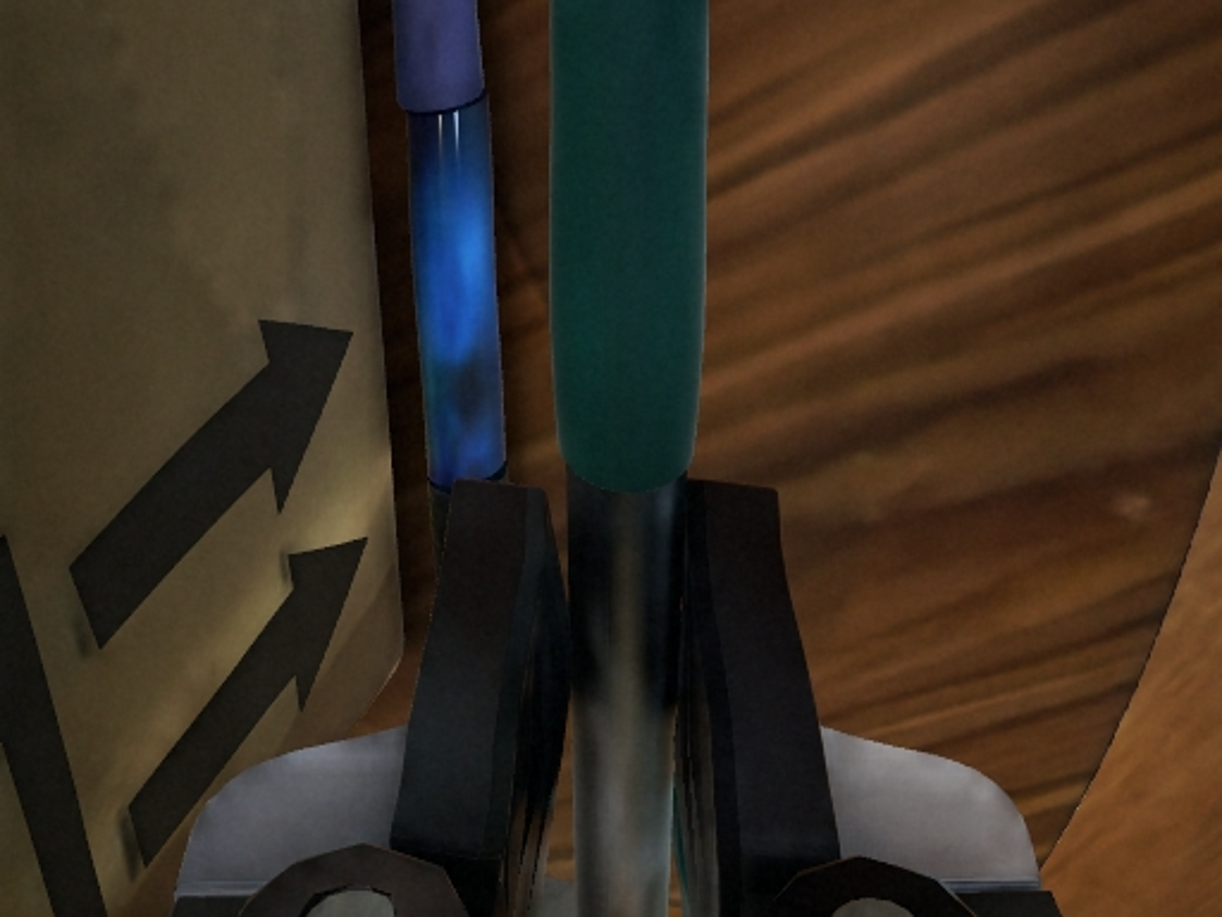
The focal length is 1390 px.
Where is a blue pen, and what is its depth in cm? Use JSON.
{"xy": [461, 142], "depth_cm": 17.0}
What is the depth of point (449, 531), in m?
0.099
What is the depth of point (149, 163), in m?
0.136
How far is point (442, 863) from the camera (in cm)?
7.6
